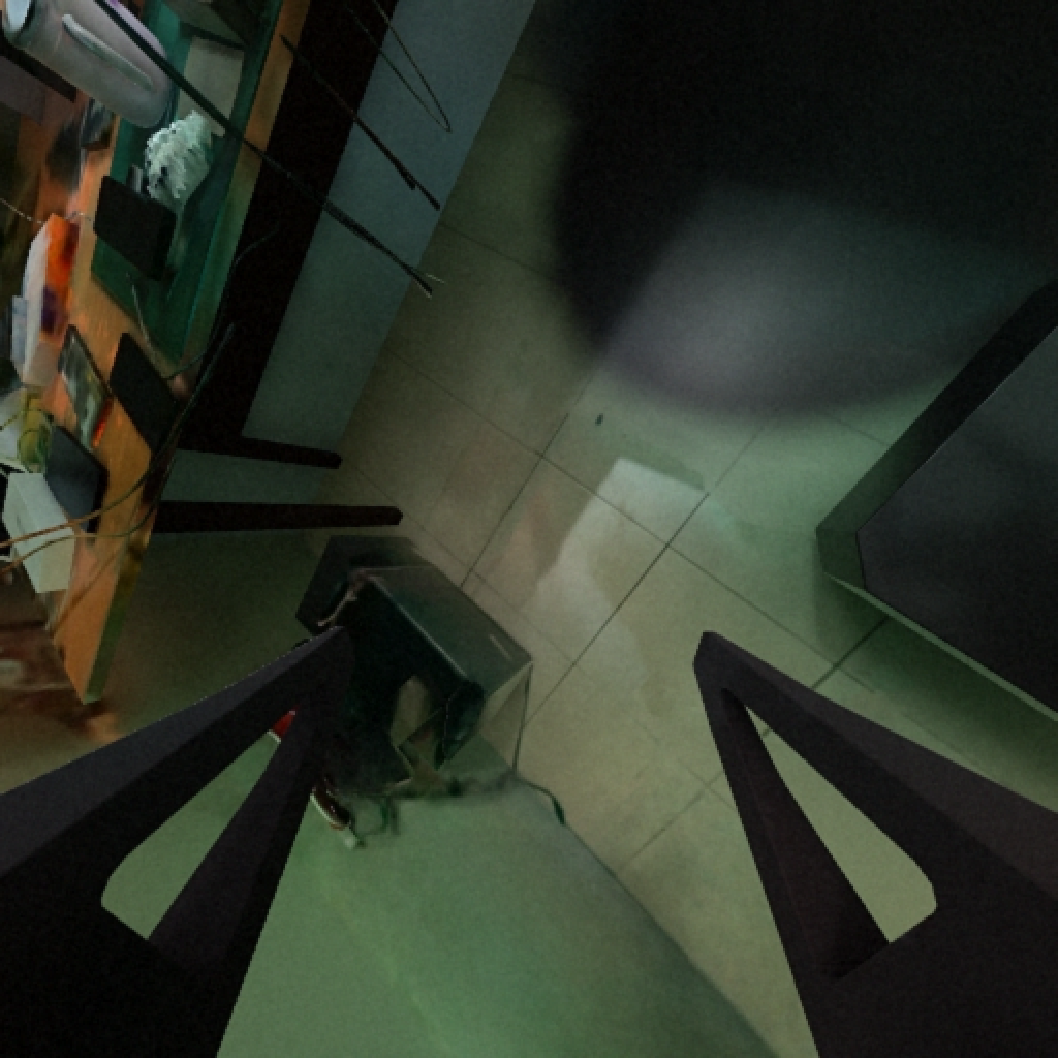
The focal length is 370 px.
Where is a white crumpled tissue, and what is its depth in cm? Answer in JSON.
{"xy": [164, 153], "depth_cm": 35.2}
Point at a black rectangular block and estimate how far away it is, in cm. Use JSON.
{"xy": [149, 246], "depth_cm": 37.9}
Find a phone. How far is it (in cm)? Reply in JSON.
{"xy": [73, 368], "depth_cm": 50.4}
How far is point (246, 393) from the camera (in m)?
1.009
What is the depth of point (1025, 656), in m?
0.484
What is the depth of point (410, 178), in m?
0.463
